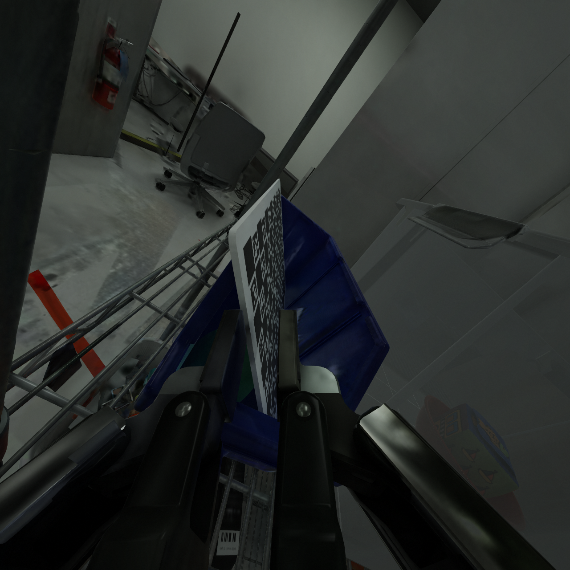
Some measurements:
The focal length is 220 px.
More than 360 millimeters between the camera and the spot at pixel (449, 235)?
no
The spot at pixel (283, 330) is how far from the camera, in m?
That's 0.083 meters.
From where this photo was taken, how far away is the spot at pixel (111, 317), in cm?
91.1 centimeters or so.
